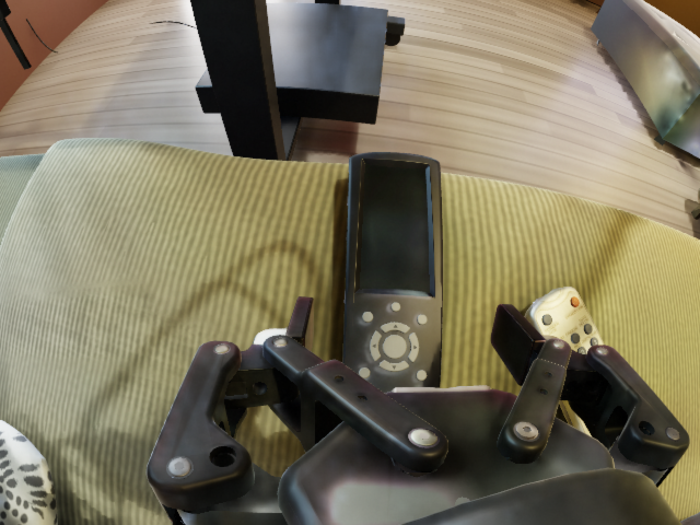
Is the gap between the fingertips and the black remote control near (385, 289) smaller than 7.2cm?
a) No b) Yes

b

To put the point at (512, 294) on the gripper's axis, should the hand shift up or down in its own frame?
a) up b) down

b

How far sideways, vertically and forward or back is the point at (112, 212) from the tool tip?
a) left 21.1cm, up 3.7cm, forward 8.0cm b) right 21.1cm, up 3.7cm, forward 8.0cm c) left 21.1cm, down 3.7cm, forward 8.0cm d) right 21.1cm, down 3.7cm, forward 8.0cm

a

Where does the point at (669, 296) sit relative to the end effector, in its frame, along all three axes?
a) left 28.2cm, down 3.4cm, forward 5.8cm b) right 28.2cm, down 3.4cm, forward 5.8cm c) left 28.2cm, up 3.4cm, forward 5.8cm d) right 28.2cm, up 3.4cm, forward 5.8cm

b

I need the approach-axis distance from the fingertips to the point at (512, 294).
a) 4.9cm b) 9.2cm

a

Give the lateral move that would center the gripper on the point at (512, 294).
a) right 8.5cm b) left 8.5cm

a

